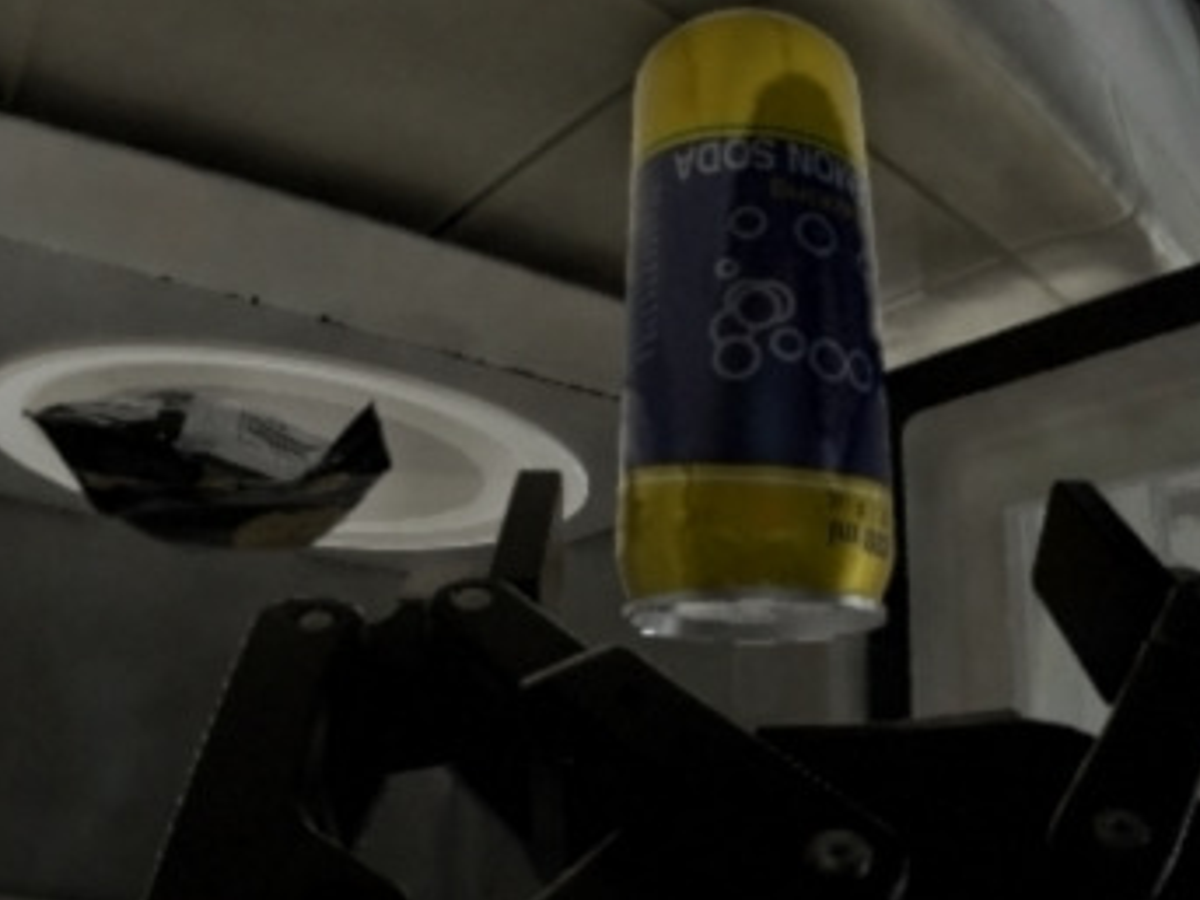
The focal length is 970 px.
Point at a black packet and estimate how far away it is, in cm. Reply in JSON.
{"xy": [201, 464], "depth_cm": 27.7}
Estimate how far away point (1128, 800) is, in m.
0.076
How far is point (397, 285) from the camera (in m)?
0.292
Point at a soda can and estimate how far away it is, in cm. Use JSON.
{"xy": [778, 341], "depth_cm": 18.7}
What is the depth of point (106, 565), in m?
0.519
